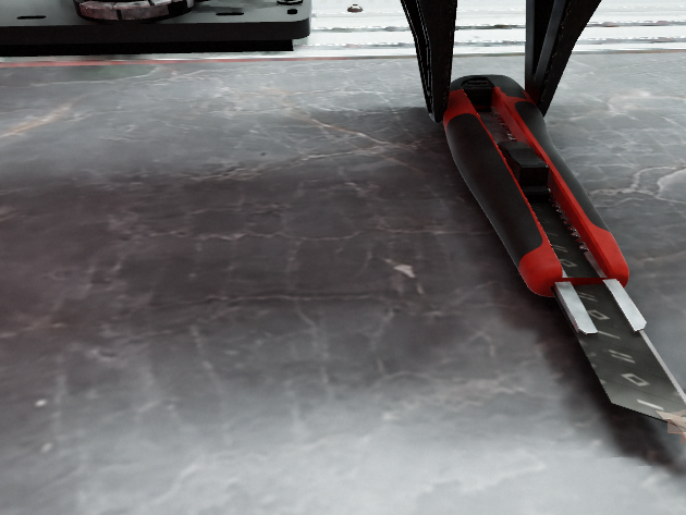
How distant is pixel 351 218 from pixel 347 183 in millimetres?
23

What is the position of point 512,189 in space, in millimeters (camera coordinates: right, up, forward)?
(55, 22, 198)

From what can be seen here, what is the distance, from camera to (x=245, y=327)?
0.571 ft

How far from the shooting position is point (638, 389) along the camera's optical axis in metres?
0.141

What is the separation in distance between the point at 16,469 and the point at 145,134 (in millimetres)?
164

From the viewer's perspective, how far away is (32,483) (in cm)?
13.7

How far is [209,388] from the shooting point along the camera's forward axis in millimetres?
157

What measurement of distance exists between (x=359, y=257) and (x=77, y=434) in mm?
94

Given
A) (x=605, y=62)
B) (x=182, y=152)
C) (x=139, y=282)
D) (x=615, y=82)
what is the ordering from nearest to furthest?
(x=139, y=282)
(x=182, y=152)
(x=615, y=82)
(x=605, y=62)

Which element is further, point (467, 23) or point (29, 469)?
point (467, 23)

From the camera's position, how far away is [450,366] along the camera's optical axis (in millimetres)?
161

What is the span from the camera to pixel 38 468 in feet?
0.461

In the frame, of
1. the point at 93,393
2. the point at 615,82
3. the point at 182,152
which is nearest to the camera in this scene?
the point at 93,393

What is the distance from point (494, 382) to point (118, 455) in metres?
0.091

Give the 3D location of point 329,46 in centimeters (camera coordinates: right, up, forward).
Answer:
(-0.8, 12.2, 35.4)

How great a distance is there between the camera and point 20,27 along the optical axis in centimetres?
33.6

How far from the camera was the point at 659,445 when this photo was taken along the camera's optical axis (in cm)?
14.0

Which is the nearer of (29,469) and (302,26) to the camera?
(29,469)

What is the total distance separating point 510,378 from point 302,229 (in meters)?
0.088

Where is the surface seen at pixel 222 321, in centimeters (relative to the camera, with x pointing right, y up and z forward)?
(-3.4, -1.8, 17.6)

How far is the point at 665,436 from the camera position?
142 mm
